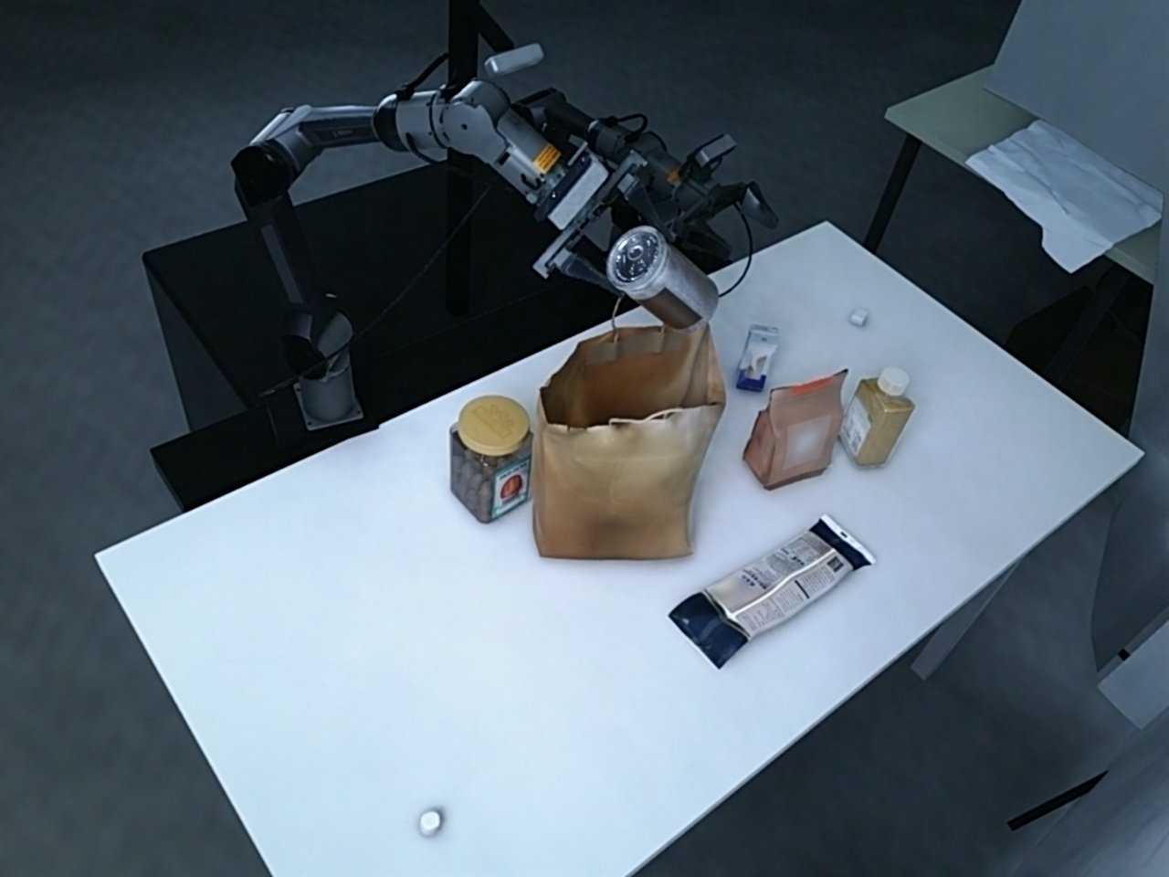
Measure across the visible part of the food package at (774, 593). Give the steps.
Physical span ≈ 8.7 cm
Edges: (754, 563), (791, 617)
Span in pixels = sqrt((791 - 754)^2 + (617 - 563)^2) = 65 px
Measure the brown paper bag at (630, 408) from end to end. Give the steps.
Physical span ≈ 31.1 cm
Edges: (616, 559), (638, 326)
Span in pixels = sqrt((638 - 616)^2 + (559 - 326)^2) = 234 px
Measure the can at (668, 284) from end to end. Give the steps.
Physical span ≈ 13.7 cm
Edges: (616, 241), (709, 319)
Span in pixels = sqrt((709 - 616)^2 + (319 - 241)^2) = 121 px
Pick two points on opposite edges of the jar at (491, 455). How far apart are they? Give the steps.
Physical span ≈ 17.8 cm
Edges: (491, 394), (491, 523)
Span in pixels = 523 - 394 = 129 px
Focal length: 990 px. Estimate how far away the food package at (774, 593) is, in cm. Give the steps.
Distance = focal length * physical span / span in pixels = 990 * 8.7 / 65 = 132.5 cm
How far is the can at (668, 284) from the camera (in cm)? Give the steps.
Distance = focal length * physical span / span in pixels = 990 * 13.7 / 121 = 112.1 cm
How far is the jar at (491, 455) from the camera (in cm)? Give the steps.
Distance = focal length * physical span / span in pixels = 990 * 17.8 / 129 = 136.6 cm
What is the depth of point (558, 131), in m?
1.71
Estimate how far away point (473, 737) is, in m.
1.15
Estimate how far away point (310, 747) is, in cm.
112.0
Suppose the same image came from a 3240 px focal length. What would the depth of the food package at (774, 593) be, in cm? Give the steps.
Distance = focal length * physical span / span in pixels = 3240 * 8.7 / 65 = 433.7 cm
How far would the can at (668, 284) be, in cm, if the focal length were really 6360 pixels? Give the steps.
Distance = focal length * physical span / span in pixels = 6360 * 13.7 / 121 = 720.1 cm
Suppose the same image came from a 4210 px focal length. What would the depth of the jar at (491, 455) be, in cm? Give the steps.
Distance = focal length * physical span / span in pixels = 4210 * 17.8 / 129 = 580.9 cm
